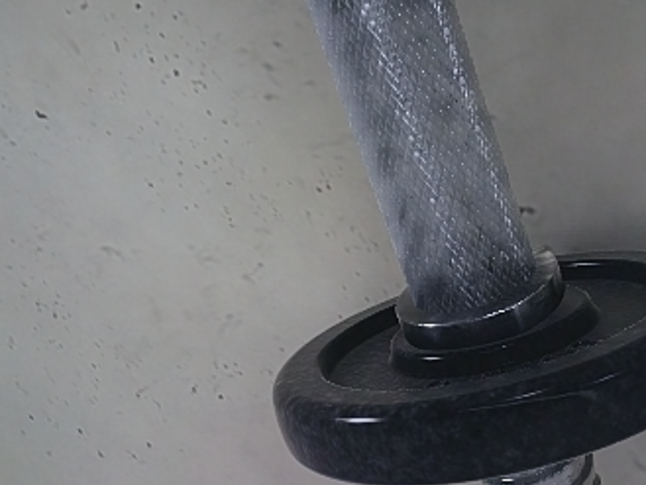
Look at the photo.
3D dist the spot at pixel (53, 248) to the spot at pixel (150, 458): 8 cm
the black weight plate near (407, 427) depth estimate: 21 cm
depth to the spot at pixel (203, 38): 30 cm
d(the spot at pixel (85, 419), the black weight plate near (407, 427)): 21 cm
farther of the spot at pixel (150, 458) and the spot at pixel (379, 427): the spot at pixel (150, 458)
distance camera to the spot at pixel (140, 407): 38 cm
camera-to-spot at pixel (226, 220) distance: 33 cm
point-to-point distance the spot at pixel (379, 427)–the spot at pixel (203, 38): 13 cm
